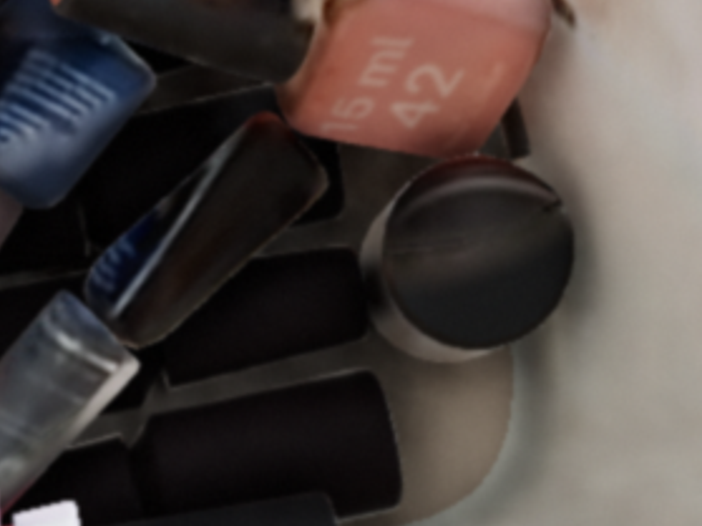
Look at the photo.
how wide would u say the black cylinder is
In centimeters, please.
3.5
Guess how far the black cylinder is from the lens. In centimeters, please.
26.7
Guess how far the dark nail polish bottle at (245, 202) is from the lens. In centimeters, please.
26.9
